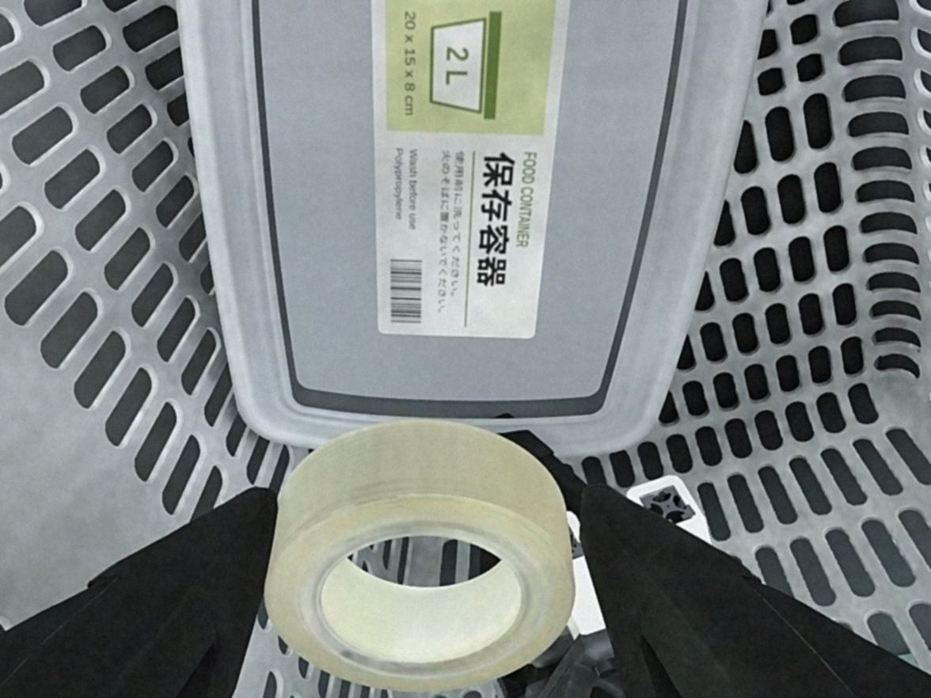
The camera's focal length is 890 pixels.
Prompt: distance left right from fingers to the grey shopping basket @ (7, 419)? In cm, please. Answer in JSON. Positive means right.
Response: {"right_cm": -10.8}

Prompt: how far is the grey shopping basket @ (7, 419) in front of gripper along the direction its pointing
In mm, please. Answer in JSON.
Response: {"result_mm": 87}

